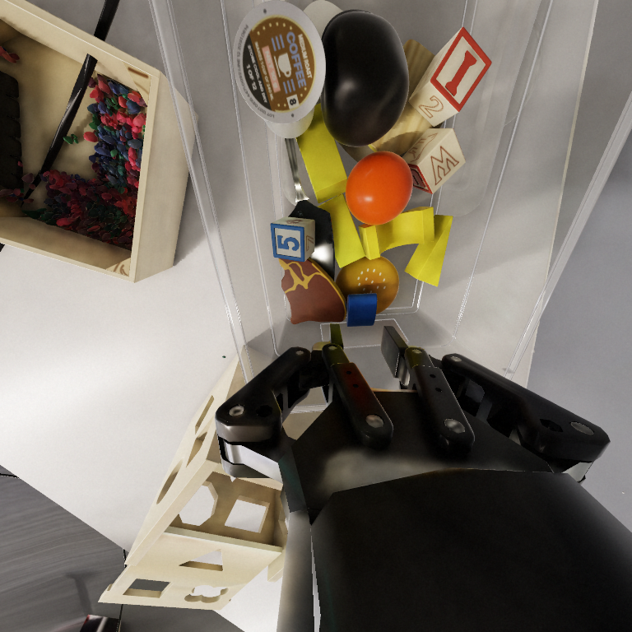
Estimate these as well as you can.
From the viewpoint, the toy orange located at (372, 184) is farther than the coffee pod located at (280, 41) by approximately 1.7 inches.
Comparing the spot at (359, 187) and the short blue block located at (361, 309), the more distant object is the short blue block located at (361, 309).
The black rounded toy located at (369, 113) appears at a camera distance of 5.5 inches.
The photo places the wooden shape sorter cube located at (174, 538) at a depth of 7.5 inches.
